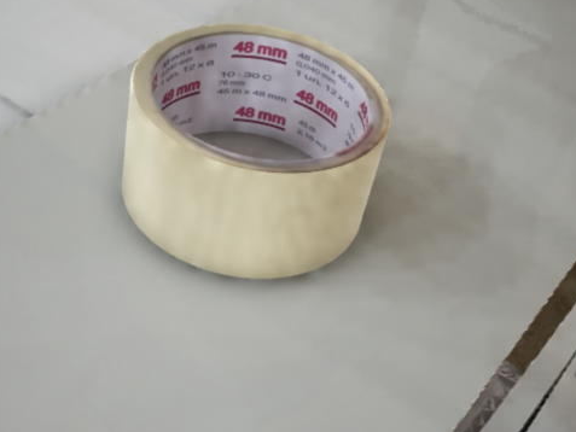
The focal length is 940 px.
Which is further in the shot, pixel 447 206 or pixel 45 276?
pixel 447 206

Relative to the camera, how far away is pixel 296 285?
0.324 meters

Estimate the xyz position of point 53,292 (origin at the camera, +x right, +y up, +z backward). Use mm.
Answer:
(-76, -25, -304)

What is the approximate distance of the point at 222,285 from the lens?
31.8 cm

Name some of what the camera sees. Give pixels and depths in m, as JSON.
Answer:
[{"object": "pale yellow tape roll", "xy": [213, 227], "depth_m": 0.308}]

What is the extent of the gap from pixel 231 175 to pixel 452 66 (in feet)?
0.634

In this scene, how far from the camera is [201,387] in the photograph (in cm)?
28.5

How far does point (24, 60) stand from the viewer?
41.5 cm

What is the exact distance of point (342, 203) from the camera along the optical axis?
31.4 cm

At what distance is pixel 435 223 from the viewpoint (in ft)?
1.181

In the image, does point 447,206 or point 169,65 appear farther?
point 447,206

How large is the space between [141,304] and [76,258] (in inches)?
1.19

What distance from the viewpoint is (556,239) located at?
1.194 ft

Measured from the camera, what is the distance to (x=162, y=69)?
1.101ft

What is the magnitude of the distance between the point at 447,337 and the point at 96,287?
118 millimetres

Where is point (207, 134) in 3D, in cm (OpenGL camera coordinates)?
(-3.3, 3.3, -38.0)

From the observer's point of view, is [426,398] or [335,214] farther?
[335,214]
